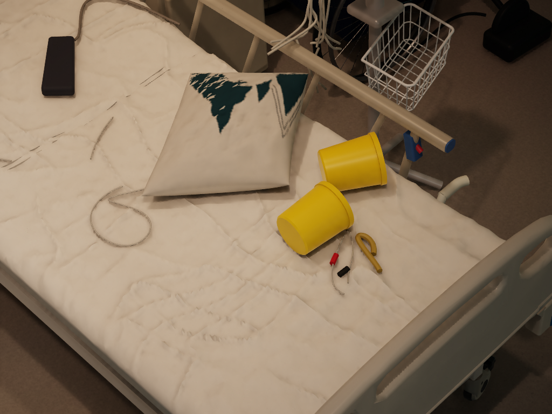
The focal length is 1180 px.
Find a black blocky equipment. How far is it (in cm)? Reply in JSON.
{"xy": [514, 46], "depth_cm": 414.6}
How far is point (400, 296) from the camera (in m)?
2.672
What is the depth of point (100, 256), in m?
2.800
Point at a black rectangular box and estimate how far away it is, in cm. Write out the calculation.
Position in the image: (57, 62)
Edge pixels: (44, 66), (74, 66)
Span in pixels = 74 − 44 = 30 px
Physical span ≈ 8.2 cm
Distance = focal length × physical span / span in pixels = 1180 × 8.2 / 30 = 322.5 cm
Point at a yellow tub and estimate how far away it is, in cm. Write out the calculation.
Position in the image: (318, 215)
Edge pixels: (284, 240), (344, 197)
Span in pixels = √((344 − 284)² + (240 − 197)²) = 74 px
Physical span ≈ 17.6 cm
Distance = focal length × physical span / span in pixels = 1180 × 17.6 / 74 = 280.6 cm
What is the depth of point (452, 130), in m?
3.973
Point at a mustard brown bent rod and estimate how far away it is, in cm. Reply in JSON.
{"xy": [370, 240], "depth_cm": 277.3}
